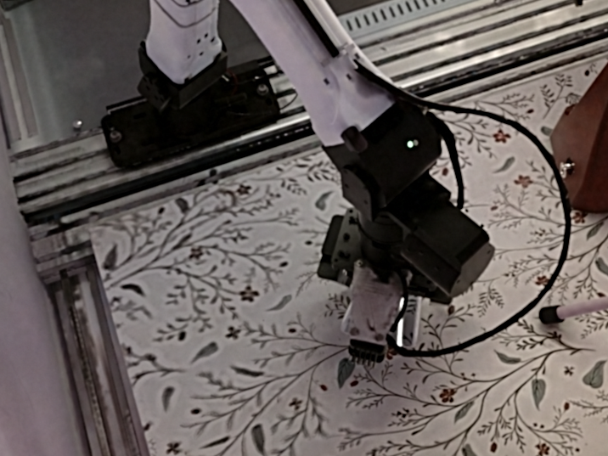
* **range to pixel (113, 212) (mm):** 1130
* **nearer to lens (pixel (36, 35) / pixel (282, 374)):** pixel (282, 374)
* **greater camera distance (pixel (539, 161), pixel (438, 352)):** pixel (539, 161)
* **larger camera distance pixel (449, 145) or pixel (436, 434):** pixel (436, 434)
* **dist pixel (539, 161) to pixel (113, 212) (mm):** 488
